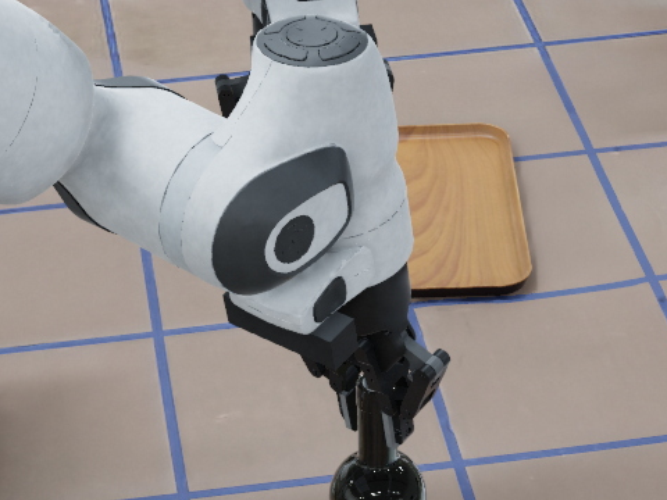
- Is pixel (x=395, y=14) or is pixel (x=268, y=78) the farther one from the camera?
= pixel (x=395, y=14)
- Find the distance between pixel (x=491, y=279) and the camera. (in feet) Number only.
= 7.3
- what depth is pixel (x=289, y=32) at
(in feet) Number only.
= 4.6
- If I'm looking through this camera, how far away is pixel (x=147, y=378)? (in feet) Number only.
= 6.9
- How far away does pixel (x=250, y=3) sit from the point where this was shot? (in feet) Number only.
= 5.6
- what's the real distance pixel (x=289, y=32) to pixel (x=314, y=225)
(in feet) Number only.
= 0.4
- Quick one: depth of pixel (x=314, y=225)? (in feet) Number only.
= 4.6
